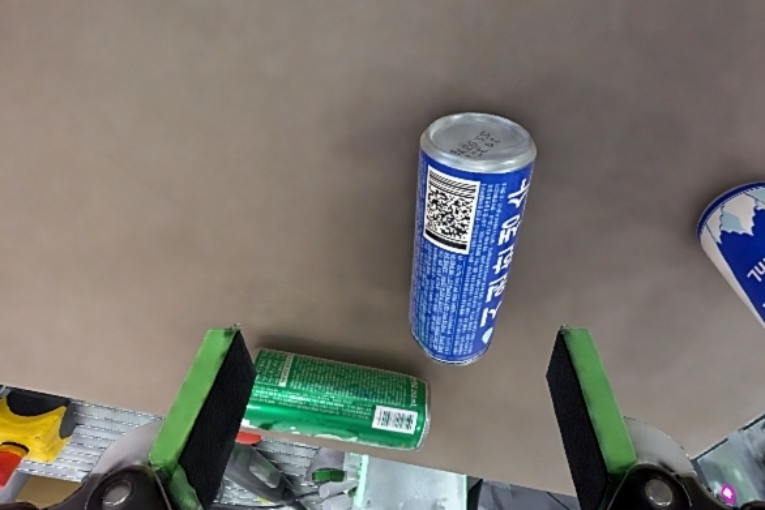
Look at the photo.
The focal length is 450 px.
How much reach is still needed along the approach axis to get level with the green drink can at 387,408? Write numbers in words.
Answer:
Eighty-four millimetres
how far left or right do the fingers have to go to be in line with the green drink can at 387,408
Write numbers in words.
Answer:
Left eighteen millimetres
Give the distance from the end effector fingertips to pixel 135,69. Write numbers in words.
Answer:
One hundred seventy-nine millimetres
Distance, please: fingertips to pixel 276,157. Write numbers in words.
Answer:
One hundred thirty-nine millimetres
